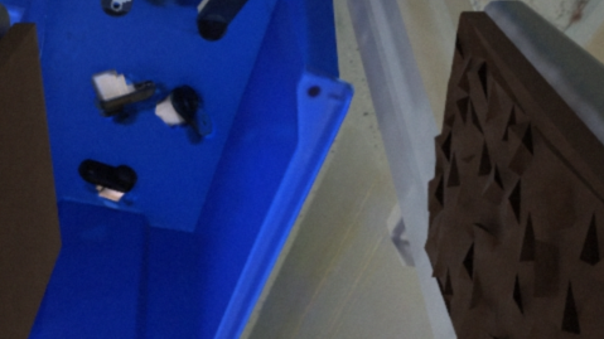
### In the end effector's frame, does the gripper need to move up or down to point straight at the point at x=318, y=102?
down

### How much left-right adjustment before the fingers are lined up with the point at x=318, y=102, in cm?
4.6 to the right

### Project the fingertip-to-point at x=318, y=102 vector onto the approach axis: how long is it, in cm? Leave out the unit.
38.0

